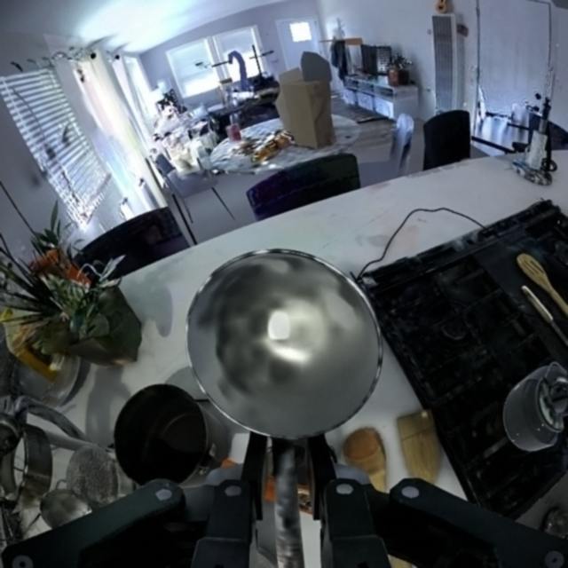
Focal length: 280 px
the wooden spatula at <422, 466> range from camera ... 31.6 cm
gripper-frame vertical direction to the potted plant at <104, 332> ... Down
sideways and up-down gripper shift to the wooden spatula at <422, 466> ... 20.5 cm right, 21.0 cm down
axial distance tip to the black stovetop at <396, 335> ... 34.9 cm
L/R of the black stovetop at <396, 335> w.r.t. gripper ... Right
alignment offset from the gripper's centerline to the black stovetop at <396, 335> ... 19.8 cm right, 3.5 cm down
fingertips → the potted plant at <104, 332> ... 44.5 cm
